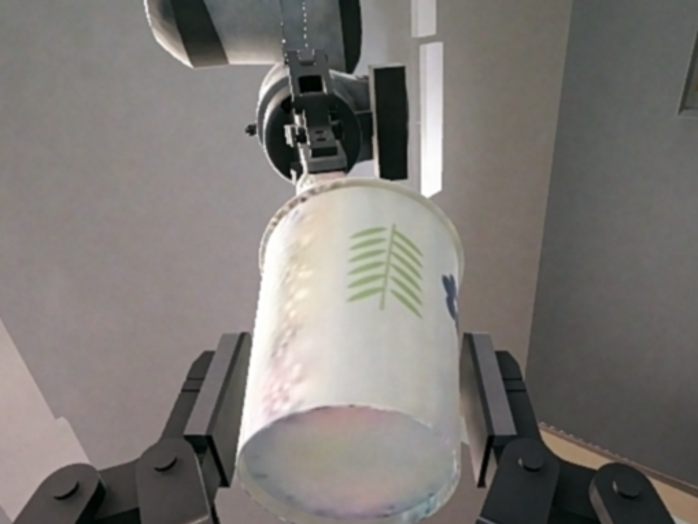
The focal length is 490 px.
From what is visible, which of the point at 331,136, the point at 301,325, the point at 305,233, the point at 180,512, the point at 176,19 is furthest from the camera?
the point at 176,19

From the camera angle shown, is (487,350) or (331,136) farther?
(331,136)

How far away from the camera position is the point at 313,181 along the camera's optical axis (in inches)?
10.42

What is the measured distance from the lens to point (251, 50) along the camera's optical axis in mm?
451

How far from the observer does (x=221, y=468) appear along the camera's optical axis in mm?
120

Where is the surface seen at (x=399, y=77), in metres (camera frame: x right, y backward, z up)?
(0.041, -0.389, 0.143)

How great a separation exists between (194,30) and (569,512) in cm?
44.5

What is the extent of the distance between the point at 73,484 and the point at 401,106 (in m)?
0.356

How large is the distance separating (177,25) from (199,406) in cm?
39.2

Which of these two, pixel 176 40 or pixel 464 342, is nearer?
pixel 464 342

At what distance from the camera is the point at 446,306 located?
0.138m

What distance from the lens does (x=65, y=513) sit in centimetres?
9.8

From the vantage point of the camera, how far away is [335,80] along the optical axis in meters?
0.410

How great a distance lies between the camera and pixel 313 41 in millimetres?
448

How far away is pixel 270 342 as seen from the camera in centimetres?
12.4

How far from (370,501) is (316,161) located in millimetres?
177

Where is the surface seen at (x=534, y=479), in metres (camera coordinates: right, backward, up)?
(0.038, -0.097, -0.045)
